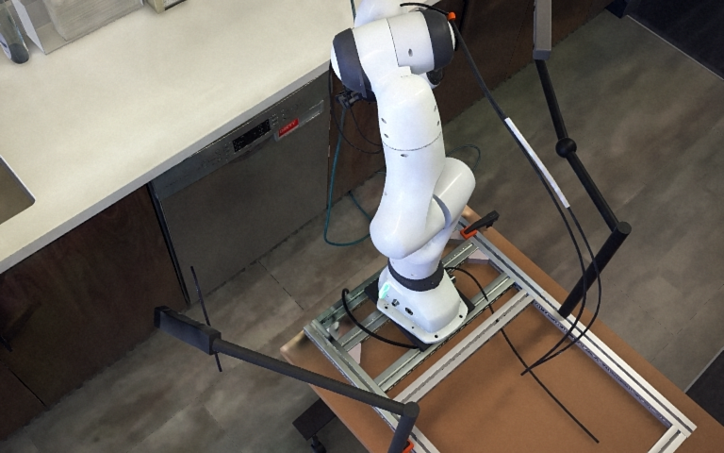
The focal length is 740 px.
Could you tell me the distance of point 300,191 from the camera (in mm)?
2433

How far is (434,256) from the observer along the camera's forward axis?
60.51 inches

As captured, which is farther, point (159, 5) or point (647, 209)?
point (647, 209)

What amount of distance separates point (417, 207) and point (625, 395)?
0.717 m

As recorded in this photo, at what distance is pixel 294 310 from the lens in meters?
2.557

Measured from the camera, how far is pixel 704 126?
10.175ft

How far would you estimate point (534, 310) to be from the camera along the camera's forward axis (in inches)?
70.08

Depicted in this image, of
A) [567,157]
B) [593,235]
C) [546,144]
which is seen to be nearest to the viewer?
[567,157]

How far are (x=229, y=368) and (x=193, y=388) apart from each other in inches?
5.09

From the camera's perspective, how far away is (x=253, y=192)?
2.215 metres

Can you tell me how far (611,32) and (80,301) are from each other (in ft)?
8.483

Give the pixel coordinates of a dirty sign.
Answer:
[303, 121]

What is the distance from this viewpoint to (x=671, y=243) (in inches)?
109.73

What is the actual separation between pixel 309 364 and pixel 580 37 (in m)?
2.306

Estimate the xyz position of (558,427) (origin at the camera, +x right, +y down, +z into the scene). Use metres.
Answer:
(0.435, 0.443, 1.630)

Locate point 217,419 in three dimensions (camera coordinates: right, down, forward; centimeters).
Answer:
(-46.0, 61.3, 234.4)

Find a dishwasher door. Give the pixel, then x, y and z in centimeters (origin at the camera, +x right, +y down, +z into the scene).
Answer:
(248,207), at (-34.8, -5.9, 225.9)

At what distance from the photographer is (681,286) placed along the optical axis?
8.836 ft

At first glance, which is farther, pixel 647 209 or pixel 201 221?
pixel 647 209
